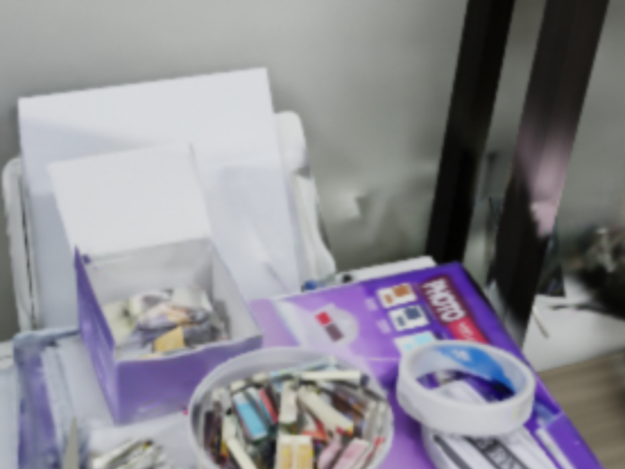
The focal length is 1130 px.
What's the range from the camera to the white tape roll at pixel <508, 372>? Answer: 747 millimetres.
What's the range from the camera to the spot at pixel <476, 388>? Answer: 732 millimetres.
What's the range from the camera to the spot at pixel <356, 118>? Answer: 1010 millimetres.
What's the range from the camera to the spot at pixel <546, 273>? Answer: 1146 millimetres.
What's the range from the camera to the spot at pixel <125, 282>? Answer: 758 millimetres.
